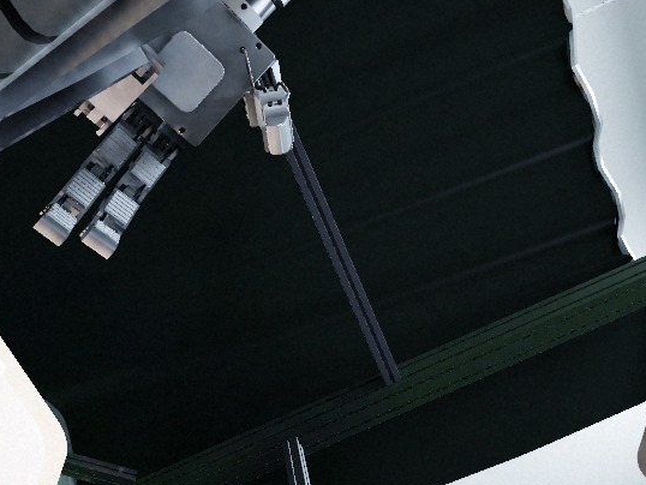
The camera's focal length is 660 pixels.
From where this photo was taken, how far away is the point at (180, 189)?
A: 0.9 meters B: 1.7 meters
B
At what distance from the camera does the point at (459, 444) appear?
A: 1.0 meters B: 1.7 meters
B
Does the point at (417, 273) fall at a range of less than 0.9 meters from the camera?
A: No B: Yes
A
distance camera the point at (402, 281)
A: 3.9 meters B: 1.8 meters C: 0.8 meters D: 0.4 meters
B
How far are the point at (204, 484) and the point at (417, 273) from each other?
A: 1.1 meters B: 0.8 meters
B
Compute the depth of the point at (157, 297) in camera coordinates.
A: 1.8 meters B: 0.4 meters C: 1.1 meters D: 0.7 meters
A
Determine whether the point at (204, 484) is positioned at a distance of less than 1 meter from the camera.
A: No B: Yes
A
